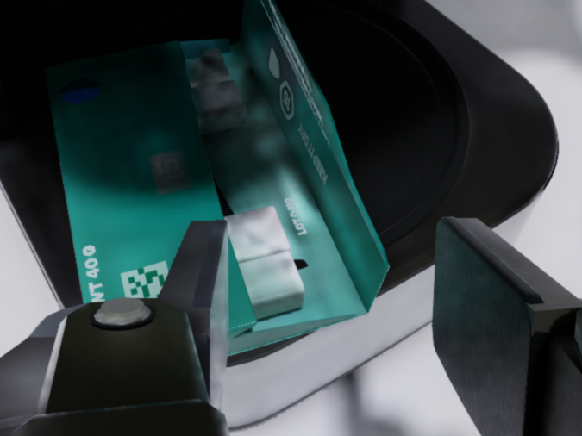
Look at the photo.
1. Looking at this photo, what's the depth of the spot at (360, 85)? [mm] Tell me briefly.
Estimated at 189 millimeters.
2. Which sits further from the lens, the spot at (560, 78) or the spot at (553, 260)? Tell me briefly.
My answer is the spot at (560, 78).
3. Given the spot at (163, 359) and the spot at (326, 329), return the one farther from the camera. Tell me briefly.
The spot at (326, 329) is more distant.
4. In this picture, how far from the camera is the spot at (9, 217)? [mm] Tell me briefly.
It's 215 millimeters away.
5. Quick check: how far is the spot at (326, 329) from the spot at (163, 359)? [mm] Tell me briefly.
Straight line: 100 millimeters.
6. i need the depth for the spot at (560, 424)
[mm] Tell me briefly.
About 66 millimeters from the camera.
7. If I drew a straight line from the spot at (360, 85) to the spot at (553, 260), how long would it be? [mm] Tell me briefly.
Just about 83 millimeters.
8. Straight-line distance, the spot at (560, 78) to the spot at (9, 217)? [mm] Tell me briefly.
That's roughly 209 millimeters.
